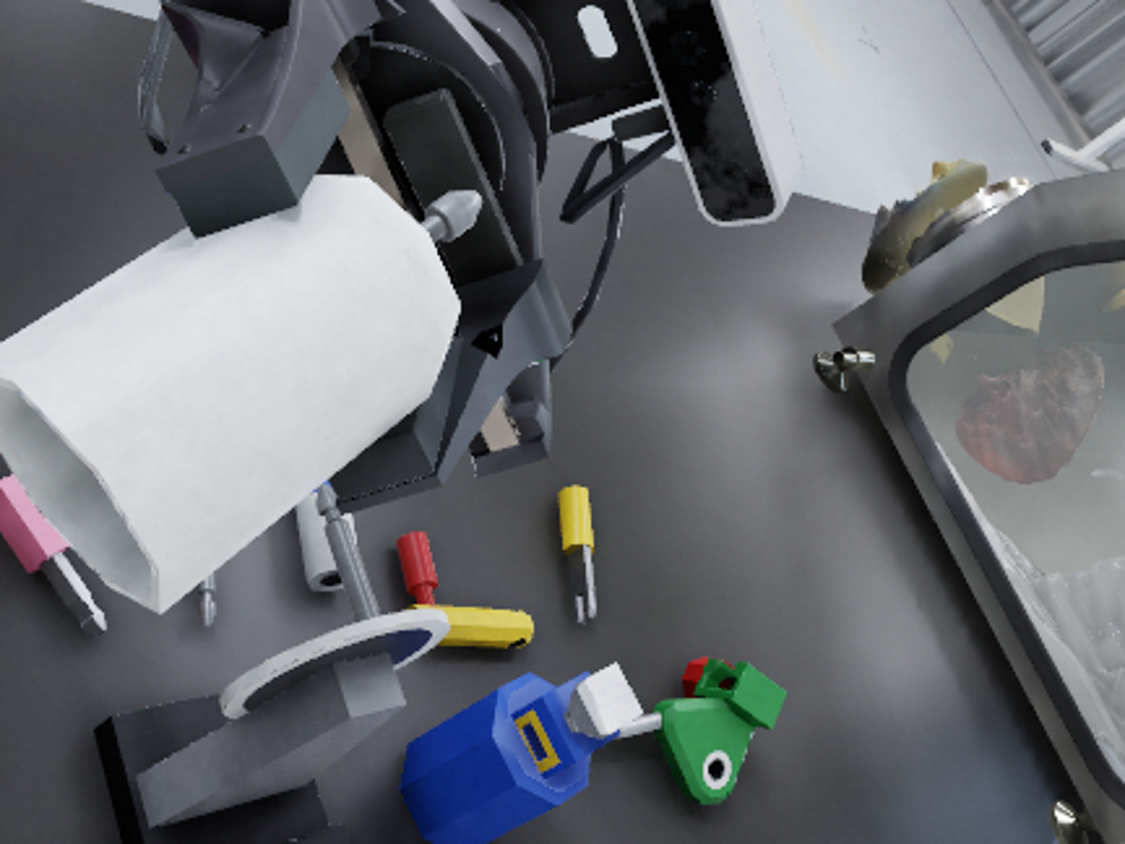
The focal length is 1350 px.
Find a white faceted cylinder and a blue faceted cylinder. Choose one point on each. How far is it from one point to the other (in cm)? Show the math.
White faceted cylinder: at (165, 459), depth ≈ 20.1 cm
Blue faceted cylinder: at (529, 769), depth ≈ 56.6 cm
Difference across the image ≈ 18.0 cm
Depth difference = 56.6 - 20.1 = 36.5 cm
Distance = √(difference across the image² + depth difference²) = √(18.0² + 36.5²) = 40.7 cm
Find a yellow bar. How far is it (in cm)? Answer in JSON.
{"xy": [485, 621], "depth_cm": 66.8}
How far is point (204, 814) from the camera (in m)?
0.512
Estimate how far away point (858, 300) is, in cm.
126.1
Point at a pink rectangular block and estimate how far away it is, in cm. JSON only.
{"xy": [37, 553], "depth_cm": 52.7}
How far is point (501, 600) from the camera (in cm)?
71.0
